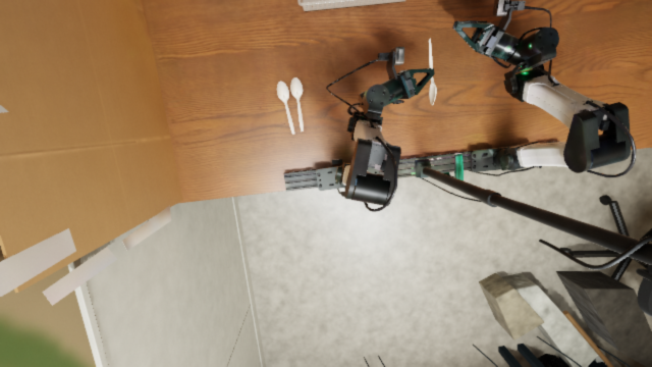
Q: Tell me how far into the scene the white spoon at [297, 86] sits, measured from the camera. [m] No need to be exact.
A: roughly 1.02 m
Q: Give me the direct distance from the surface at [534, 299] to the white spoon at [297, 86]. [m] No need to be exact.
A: roughly 1.78 m
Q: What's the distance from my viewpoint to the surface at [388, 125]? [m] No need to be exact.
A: roughly 1.06 m
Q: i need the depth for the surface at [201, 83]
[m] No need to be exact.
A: roughly 1.02 m
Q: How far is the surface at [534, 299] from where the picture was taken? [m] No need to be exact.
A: roughly 1.83 m
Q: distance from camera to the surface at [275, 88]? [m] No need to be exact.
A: roughly 1.03 m
